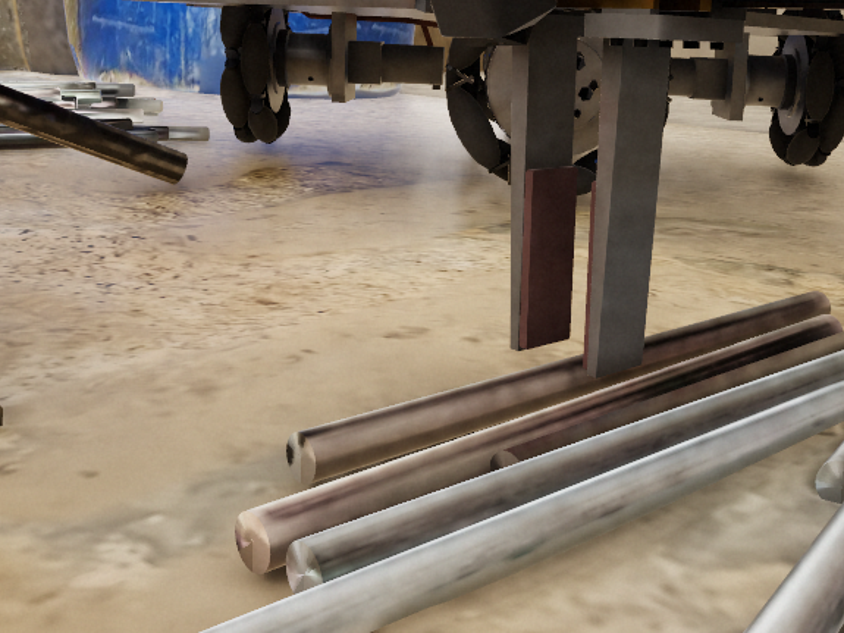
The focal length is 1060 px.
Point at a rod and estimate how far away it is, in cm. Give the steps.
Location: (545, 527)
Edges: (532, 501), (554, 556)
Apparent size = √((554 - 532)² + (556 - 501)²) = 59 px
Real size ≈ 1.2 cm
Depth = focal length · real size / apparent size = 1060 · 1.2 / 59 = 21.6 cm
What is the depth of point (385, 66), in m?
0.864
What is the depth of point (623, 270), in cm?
29.6
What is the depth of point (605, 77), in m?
0.283
